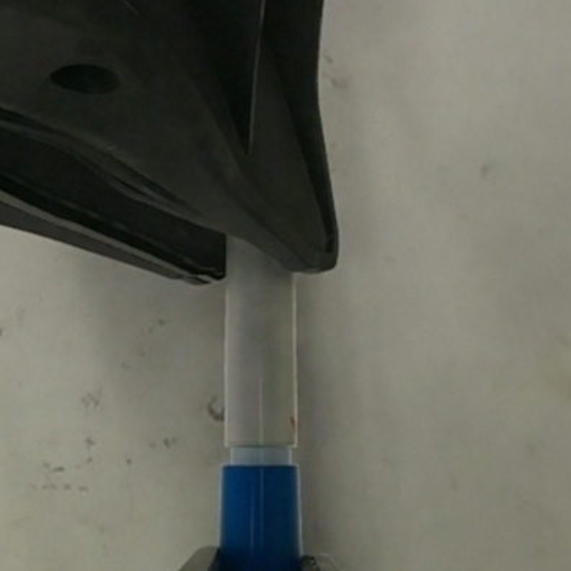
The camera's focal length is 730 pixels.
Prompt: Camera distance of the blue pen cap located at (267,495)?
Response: Approximately 12.4 cm.

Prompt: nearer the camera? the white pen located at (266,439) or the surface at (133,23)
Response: Looks like the surface at (133,23).

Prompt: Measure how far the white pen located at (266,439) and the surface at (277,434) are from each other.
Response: I get 0.2 cm.

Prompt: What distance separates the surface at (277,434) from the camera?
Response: I'd say 12.8 cm.

